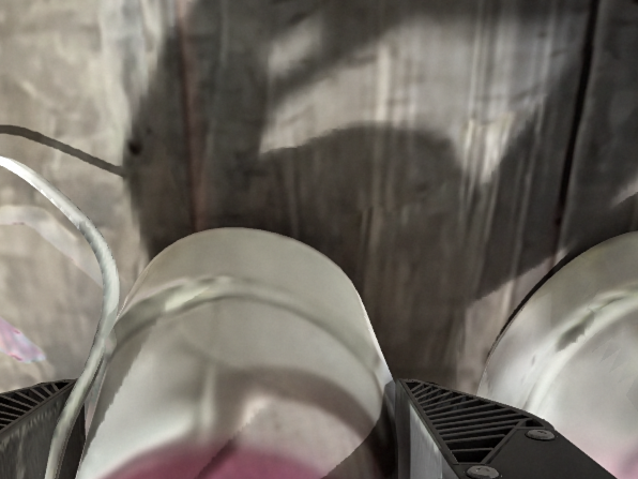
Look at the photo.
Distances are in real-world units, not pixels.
point (244, 117) to point (289, 166) straight line - 1.8cm
nearer item, point (181, 420) vs point (429, 359) - point (181, 420)
point (456, 299) observed depth - 20.4cm
Euclidean distance point (181, 420) to point (213, 40) - 10.0cm
